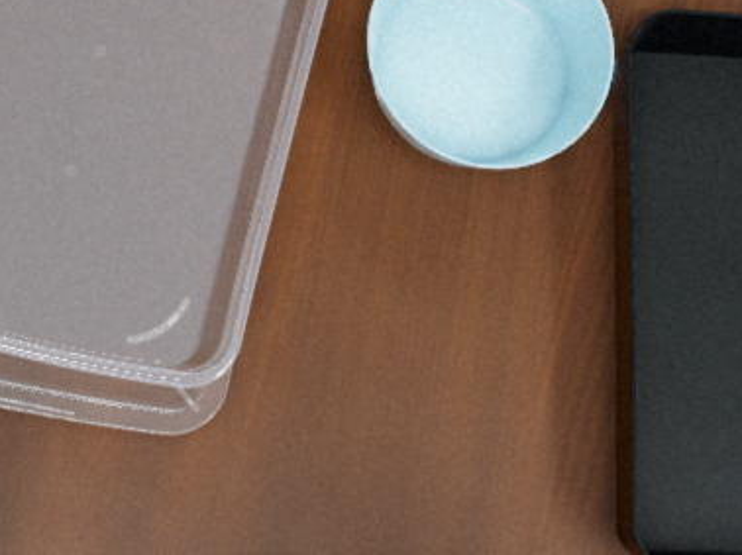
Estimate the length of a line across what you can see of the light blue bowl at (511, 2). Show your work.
True span ~ 11.8 cm
Edges: (367, 47), (614, 47)
Span in pixels = 614 - 367 = 247 px
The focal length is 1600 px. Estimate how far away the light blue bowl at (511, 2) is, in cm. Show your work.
Distance from the camera = focal length * true span / span in pixels = 1600 * 11.8 / 247 = 76.4 cm
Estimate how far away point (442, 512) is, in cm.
75.6
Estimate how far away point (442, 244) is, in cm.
78.1
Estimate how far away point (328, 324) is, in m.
0.766
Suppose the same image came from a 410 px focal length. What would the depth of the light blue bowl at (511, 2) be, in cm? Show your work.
Distance from the camera = focal length * true span / span in pixels = 410 * 11.8 / 247 = 19.6 cm
